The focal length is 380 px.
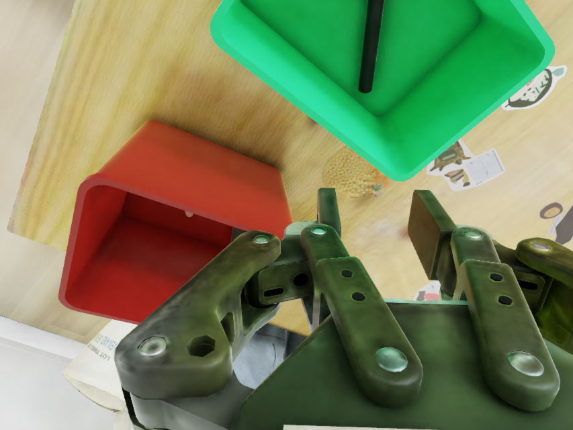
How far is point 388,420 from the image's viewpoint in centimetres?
6.7

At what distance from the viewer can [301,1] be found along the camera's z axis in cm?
23.3

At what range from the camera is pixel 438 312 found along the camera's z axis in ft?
0.303

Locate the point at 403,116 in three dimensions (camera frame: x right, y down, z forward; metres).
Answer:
(0.081, -0.068, 0.263)

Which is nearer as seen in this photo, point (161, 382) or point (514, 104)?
point (161, 382)

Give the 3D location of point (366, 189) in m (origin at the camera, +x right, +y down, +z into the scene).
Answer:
(0.070, -0.023, 0.333)

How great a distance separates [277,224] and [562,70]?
0.229 meters

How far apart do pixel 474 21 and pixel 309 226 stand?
205 mm

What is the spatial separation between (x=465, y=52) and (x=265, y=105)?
138 mm

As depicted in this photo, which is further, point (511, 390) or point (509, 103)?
point (509, 103)

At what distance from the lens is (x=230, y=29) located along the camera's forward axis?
193 millimetres

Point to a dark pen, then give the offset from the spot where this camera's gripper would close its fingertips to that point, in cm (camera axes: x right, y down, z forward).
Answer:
[369,48], offset (1.5, -10.3, 7.4)

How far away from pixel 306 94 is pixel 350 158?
4.31 inches

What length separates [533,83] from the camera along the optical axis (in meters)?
0.271

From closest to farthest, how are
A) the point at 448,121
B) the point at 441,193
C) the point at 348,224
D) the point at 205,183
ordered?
the point at 448,121
the point at 205,183
the point at 441,193
the point at 348,224

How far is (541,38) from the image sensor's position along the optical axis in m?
0.180

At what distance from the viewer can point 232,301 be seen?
3.98 inches

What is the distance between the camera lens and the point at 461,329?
8.7 centimetres
